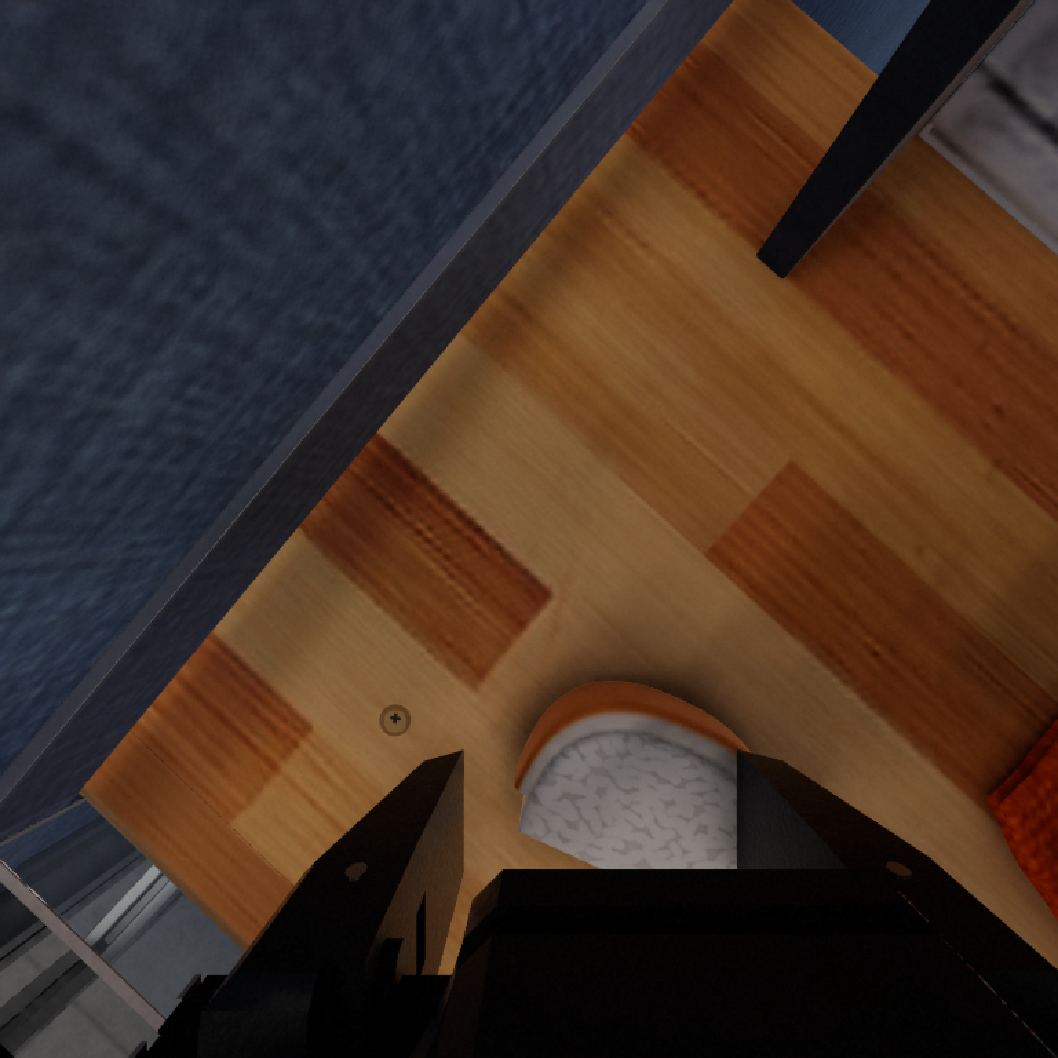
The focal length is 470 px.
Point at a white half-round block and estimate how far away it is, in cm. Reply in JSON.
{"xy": [645, 787], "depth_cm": 9.8}
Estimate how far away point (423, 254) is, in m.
0.10
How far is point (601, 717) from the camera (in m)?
0.10
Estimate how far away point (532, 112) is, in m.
0.09
